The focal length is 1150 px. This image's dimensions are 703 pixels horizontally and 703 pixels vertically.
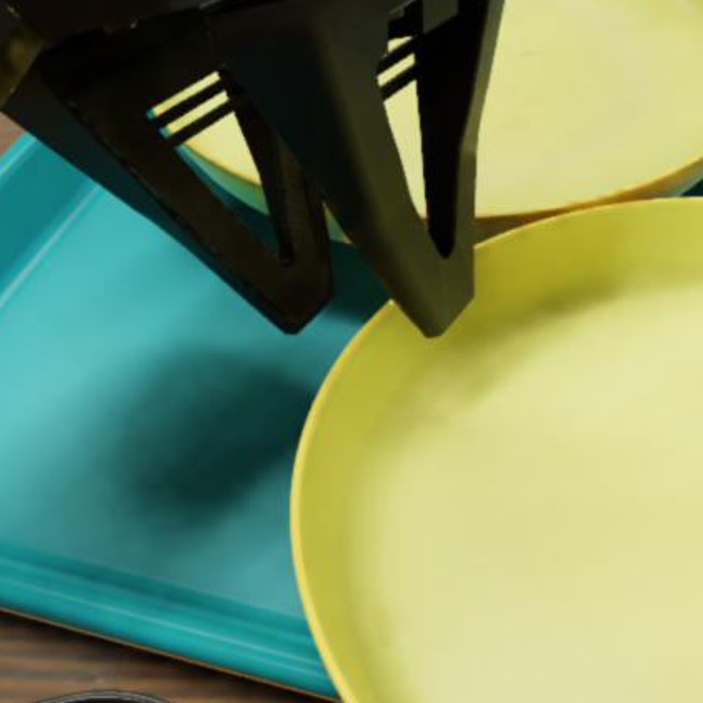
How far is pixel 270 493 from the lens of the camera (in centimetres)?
24.3

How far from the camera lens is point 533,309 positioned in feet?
0.85

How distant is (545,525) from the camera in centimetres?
21.3

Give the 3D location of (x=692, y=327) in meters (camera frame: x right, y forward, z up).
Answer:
(0.079, 0.257, 0.006)

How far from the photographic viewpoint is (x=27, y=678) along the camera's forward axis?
224mm

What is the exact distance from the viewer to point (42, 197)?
308 mm

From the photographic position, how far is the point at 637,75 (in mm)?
330

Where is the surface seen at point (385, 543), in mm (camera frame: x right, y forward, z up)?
(7, 212, -35)

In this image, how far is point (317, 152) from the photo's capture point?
0.614ft

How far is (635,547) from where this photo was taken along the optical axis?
20.7cm

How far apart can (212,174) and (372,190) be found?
0.11 metres

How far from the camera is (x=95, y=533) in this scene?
241 millimetres

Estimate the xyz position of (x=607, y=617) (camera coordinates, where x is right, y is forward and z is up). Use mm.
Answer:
(44, 196, -46)

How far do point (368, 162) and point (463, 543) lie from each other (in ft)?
0.24
